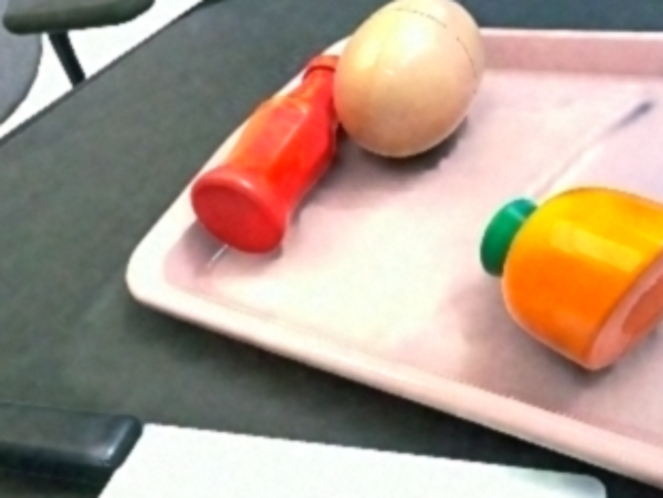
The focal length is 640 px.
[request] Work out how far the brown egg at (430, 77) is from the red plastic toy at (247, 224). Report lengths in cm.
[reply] 6.5 cm
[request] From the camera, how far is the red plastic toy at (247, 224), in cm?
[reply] 18.1 cm
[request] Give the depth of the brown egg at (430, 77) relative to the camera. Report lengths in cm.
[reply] 17.7 cm
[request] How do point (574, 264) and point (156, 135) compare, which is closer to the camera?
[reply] point (574, 264)
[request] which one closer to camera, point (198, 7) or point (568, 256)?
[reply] point (568, 256)
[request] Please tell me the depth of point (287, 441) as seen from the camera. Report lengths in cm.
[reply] 14.2 cm
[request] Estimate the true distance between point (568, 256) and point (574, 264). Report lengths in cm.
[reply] 0.2 cm
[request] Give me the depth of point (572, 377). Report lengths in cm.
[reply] 13.8 cm
